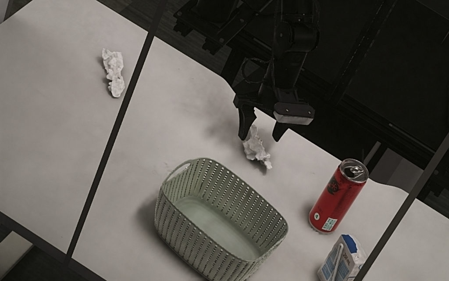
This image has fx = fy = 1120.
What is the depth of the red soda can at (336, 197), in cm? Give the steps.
Real size ≈ 15.2 cm
Opposite edges: (316, 230), (360, 162)
Size in pixels = √((360 − 316)² + (230 − 162)²) = 81 px
Depth = focal length × real size ÷ size in pixels = 1120 × 15.2 ÷ 81 = 210.2 cm
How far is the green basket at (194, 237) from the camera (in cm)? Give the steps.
Real size ≈ 22.0 cm
Opposite edges: (166, 177), (262, 263)
Size in pixels = √((262 − 166)² + (263 − 177)²) = 129 px
Depth = focal length × real size ÷ size in pixels = 1120 × 22.0 ÷ 129 = 191.0 cm
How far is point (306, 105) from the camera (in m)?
2.018
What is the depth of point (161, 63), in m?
2.233
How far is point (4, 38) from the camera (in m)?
2.128
